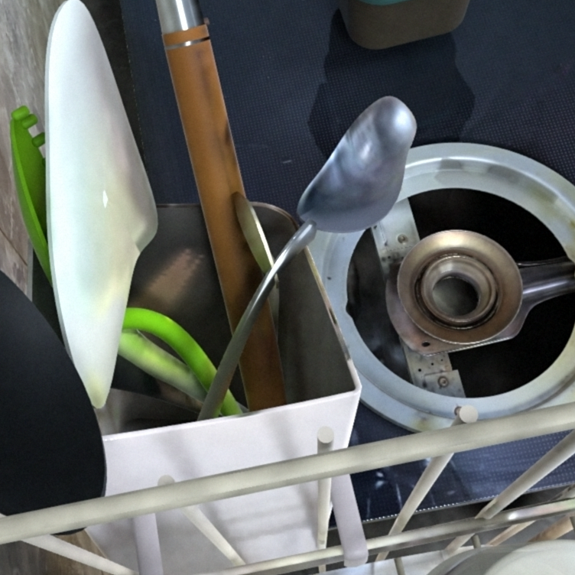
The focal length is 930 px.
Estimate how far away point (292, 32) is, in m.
0.721
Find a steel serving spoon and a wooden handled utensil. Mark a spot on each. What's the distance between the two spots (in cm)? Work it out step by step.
Steel serving spoon: at (363, 164), depth ≈ 33.7 cm
Wooden handled utensil: at (219, 197), depth ≈ 30.9 cm
Difference in the image plane ≈ 5.4 cm
Depth difference = 33.7 − 30.9 = 2.8 cm
Distance = √(difference in the image plane² + depth difference²) = √(5.4² + 2.8²) = 6.1 cm
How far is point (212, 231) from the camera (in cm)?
31.5
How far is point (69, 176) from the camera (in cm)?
27.9
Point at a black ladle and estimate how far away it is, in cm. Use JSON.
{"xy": [11, 420], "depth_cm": 24.2}
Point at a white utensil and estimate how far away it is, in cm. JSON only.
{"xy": [98, 140], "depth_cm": 29.3}
